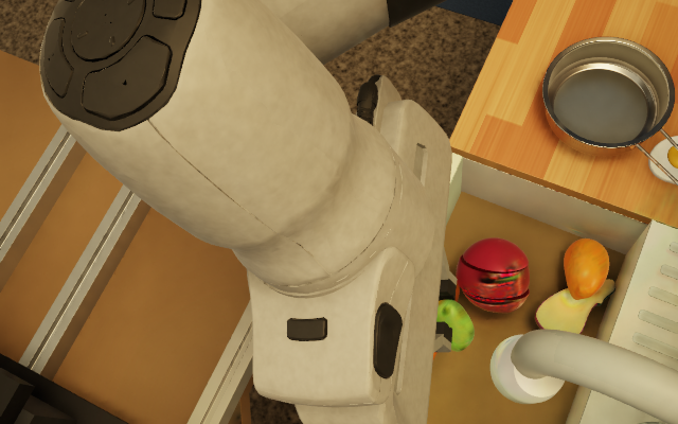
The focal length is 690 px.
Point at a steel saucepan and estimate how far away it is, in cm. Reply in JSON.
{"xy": [582, 103], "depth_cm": 55.1}
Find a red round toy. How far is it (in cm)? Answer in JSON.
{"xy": [473, 276], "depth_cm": 55.0}
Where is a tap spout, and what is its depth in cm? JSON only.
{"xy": [610, 368], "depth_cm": 26.1}
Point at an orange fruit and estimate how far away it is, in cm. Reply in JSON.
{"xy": [583, 265], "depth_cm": 55.0}
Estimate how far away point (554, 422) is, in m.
0.554
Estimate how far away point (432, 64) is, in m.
1.192
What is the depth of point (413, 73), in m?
1.191
